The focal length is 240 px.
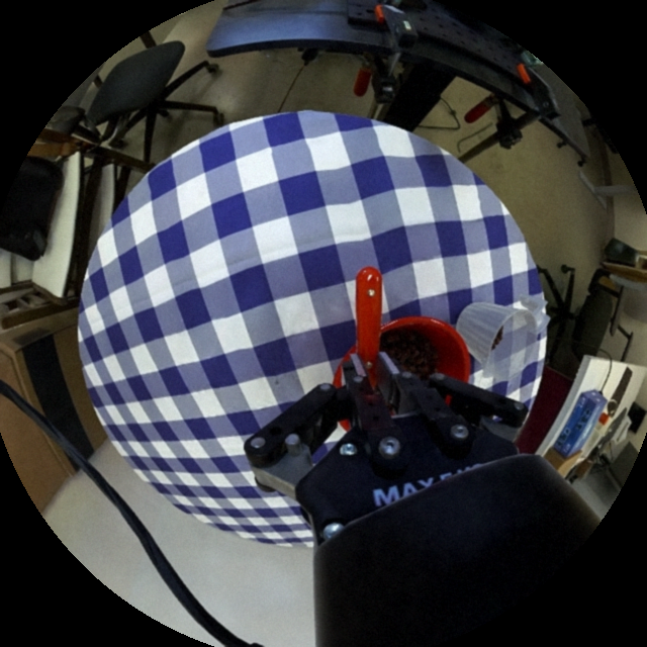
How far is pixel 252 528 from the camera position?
403 millimetres

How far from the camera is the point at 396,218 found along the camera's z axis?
0.235m

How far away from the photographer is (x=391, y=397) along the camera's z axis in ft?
0.439

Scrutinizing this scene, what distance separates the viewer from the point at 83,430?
0.518 meters

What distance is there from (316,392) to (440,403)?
58 millimetres

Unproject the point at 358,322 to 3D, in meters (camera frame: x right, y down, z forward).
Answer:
(0.023, 0.000, 0.153)

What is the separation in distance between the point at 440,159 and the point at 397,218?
0.106 metres

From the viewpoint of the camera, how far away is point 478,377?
299 millimetres

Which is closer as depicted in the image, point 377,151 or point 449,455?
point 449,455

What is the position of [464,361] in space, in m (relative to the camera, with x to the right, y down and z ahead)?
(0.158, 0.042, 0.228)

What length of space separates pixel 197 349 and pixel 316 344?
0.500ft

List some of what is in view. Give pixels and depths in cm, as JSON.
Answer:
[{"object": "clear measuring cup", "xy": [485, 319], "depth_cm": 21.2}, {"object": "desk chair", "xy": [586, 321], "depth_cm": 63.5}, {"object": "red bowl", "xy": [439, 335], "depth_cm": 24.2}, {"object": "blue carton", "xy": [560, 443], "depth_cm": 38.5}]

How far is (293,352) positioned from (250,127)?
0.276m

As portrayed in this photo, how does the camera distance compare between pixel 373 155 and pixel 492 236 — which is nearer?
pixel 373 155

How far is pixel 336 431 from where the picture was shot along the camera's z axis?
12.22 inches

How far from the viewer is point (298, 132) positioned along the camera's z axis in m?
0.202

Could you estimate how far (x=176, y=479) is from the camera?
1.137 feet

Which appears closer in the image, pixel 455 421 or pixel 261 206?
pixel 455 421
